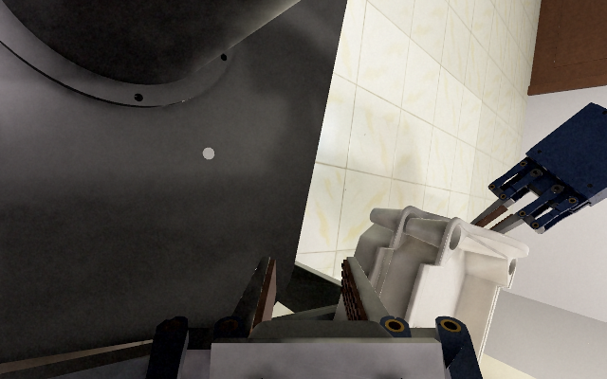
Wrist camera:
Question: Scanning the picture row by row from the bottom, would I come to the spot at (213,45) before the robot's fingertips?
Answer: No.

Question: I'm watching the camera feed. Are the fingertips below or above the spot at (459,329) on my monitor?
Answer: In the photo, the fingertips are above the spot at (459,329).

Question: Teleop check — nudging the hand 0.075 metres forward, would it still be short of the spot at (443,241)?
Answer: yes

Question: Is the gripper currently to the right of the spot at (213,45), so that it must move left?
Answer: yes

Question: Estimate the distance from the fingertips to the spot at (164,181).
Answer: My estimate: 17.8 centimetres.

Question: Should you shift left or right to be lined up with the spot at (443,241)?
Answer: Right!

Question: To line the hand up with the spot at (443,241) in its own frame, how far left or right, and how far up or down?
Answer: The gripper should go 13.6 centimetres right and 2.7 centimetres down.

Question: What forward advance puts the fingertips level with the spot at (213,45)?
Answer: That'd be 2.8 centimetres.

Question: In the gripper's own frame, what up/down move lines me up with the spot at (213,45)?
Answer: Shift 12.6 centimetres up.

